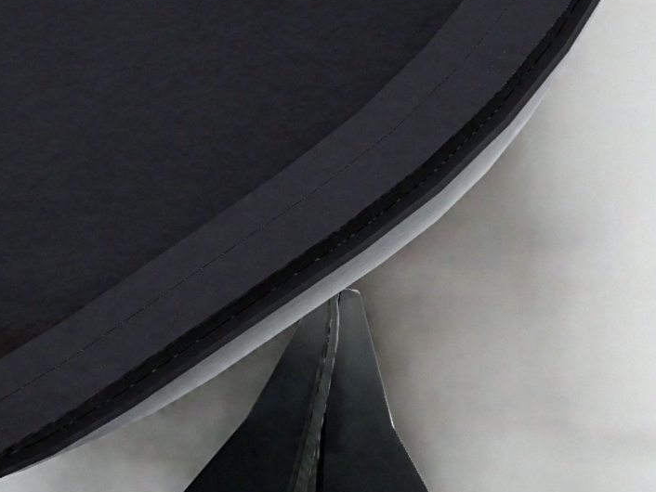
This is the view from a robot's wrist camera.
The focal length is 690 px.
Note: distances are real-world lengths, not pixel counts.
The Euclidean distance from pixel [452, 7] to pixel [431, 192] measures 0.055 meters.
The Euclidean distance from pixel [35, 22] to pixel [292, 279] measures 0.087 meters.
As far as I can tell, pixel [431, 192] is 0.062 meters from the camera.
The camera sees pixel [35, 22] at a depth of 0.123 meters.
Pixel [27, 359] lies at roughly 0.061 meters from the camera.
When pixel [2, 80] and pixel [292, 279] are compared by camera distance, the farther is pixel [2, 80].
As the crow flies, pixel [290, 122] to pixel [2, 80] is 0.052 meters.
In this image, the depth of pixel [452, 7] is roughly 0.105 meters.
